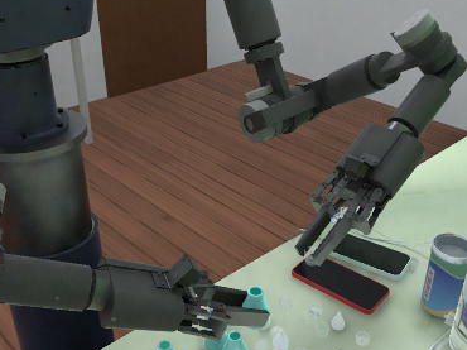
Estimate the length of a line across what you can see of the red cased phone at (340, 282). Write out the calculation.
Actual size ≈ 15.9 cm
Opposite edges: (300, 262), (382, 303)
Apparent size = √((382 - 300)² + (303 - 262)²) = 92 px
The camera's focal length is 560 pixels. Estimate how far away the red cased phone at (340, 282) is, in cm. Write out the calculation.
Distance = focal length × actual size / apparent size = 560 × 15.9 / 92 = 96.8 cm
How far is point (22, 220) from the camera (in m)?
0.892
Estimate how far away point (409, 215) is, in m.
1.133
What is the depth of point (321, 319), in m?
0.869
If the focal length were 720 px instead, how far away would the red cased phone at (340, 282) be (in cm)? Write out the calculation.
Distance = focal length × actual size / apparent size = 720 × 15.9 / 92 = 124.4 cm
